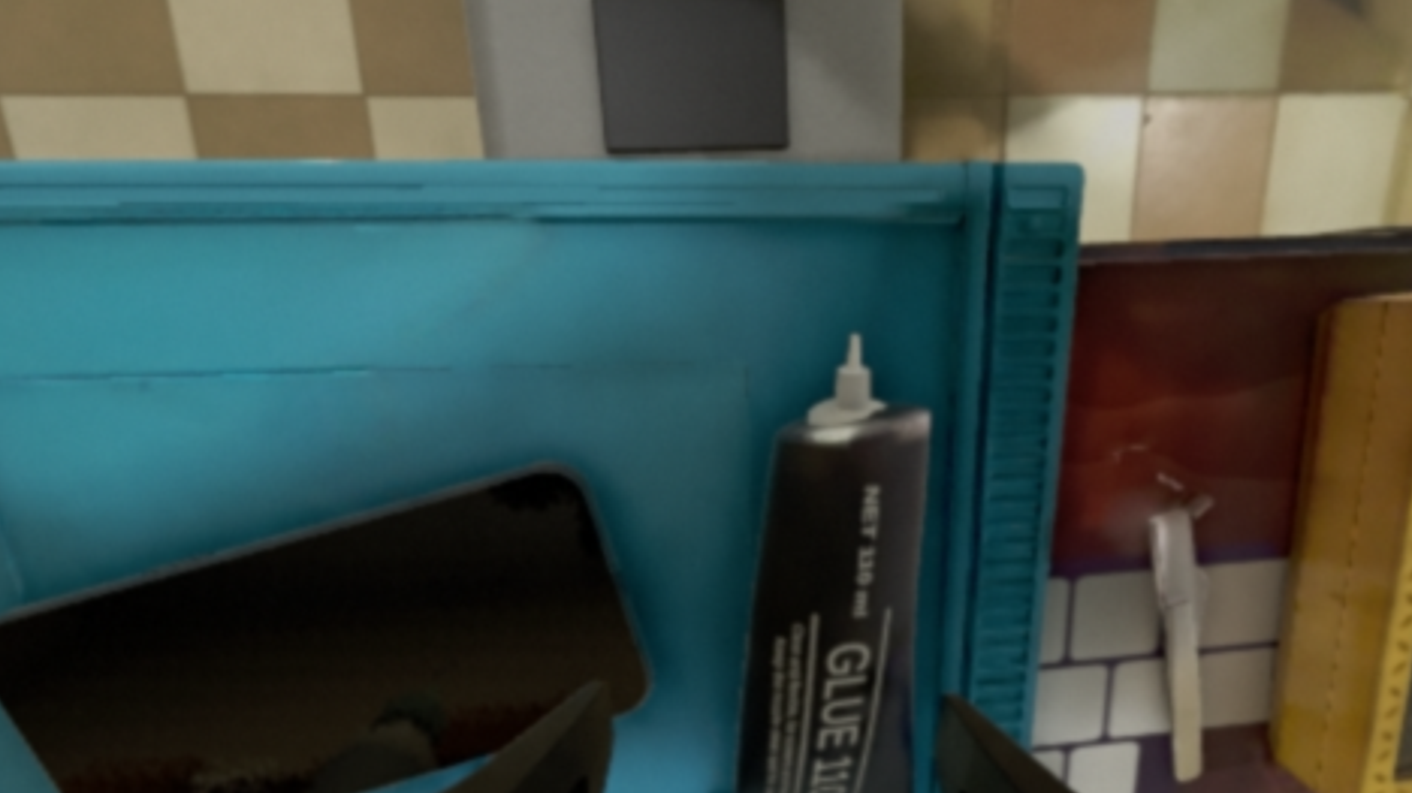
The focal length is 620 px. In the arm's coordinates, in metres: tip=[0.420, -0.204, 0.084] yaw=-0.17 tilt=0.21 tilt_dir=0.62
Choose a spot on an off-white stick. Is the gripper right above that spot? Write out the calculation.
Off-white stick: pixel (1181, 728)
Where the gripper would land: (738, 555)
Error right in the picture ≈ 0.148 m
Error up in the picture ≈ -0.066 m
Picture right, in the arm's axes = (cos(yaw), sin(yaw)) = (cos(-0.17), sin(-0.17)) = (0.986, -0.169)
Picture up, in the arm's axes = (-sin(yaw), cos(yaw)) = (0.169, 0.986)
Move = error right × picture right + error up × picture up = 0.148 × (0.986, -0.169) + (-0.066) × (0.169, 0.986) = (0.135, -0.090) m
New position = tip + move = (0.420, -0.204) + (0.135, -0.090) = (0.555, -0.294) m
Distance to move = √(0.135² + (-0.090)²) = 0.162 m
Lined up (within 0.02 m)? 0.162 ≥ 0.02, so no
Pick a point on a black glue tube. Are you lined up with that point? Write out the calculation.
Black glue tube: pixel (861, 499)
Where the gripper would land: (738, 555)
Error right in the picture ≈ 0.024 m
Error up in the picture ≈ 0.028 m
Picture right, in the arm's axes = (cos(yaw), sin(yaw)) = (cos(-0.17), sin(-0.17)) = (0.986, -0.169)
Picture up, in the arm's axes = (-sin(yaw), cos(yaw)) = (0.169, 0.986)
Move = error right × picture right + error up × picture up = 0.024 × (0.986, -0.169) + 0.028 × (0.169, 0.986) = (0.028, 0.024) m
New position = tip + move = (0.420, -0.204) + (0.028, 0.024) = (0.448, -0.180) m
Distance to move = √(0.028² + 0.024²) = 0.037 m
Lined up (within 0.02 m)? 0.037 ≥ 0.02, so no
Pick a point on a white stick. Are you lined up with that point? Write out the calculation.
White stick: pixel (1175, 544)
Where the gripper would land: (738, 555)
Error right in the picture ≈ 0.134 m
Error up in the picture ≈ 0.001 m
Picture right, in the arm's axes = (cos(yaw), sin(yaw)) = (cos(-0.17), sin(-0.17)) = (0.986, -0.169)
Picture up, in the arm's axes = (-sin(yaw), cos(yaw)) = (0.169, 0.986)
Move = error right × picture right + error up × picture up = 0.134 × (0.986, -0.169) + 0.001 × (0.169, 0.986) = (0.132, -0.022) m
New position = tip + move = (0.420, -0.204) + (0.132, -0.022) = (0.552, -0.226) m
Distance to move = √(0.132² + (-0.022)²) = 0.134 m
Lined up (within 0.02 m)? 0.134 ≥ 0.02, so no
